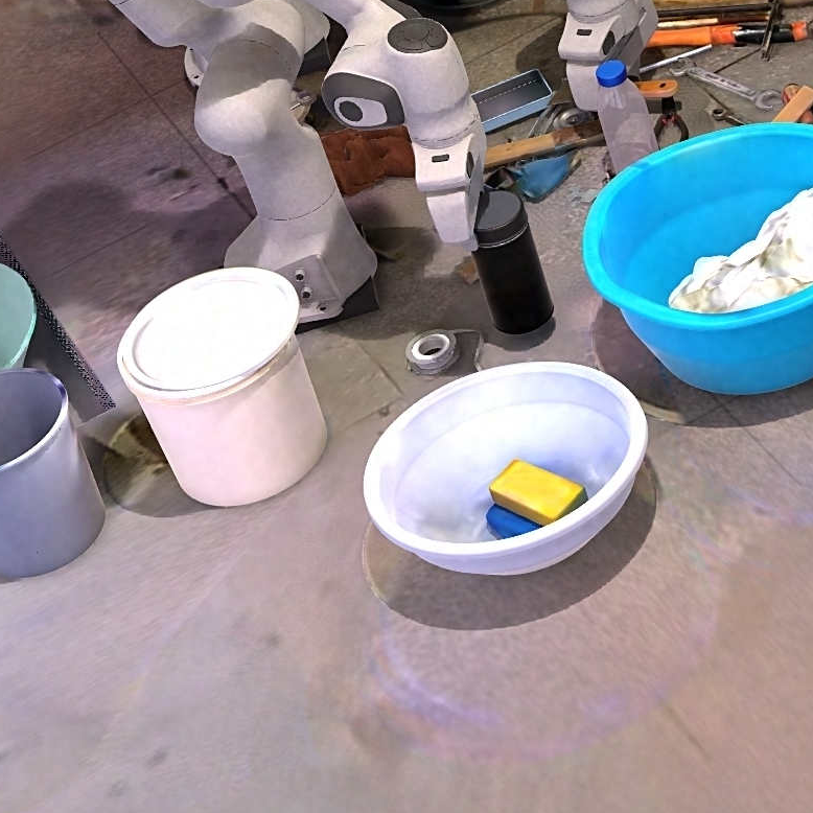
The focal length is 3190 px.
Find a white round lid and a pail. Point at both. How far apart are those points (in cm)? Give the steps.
White round lid: pixel (194, 323), depth ≈ 395.8 cm
Pail: pixel (239, 454), depth ≈ 391.6 cm
Difference across the image ≈ 17.1 cm
Depth difference = 395.8 − 391.6 = 4.2 cm
Total distance = √(difference across the image² + depth difference²) = √(17.1² + 4.2²) = 17.6 cm
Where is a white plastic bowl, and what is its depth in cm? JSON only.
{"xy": [416, 478], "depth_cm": 383.8}
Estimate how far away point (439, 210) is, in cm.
383.9
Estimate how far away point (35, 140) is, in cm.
476.5
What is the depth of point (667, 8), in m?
4.506
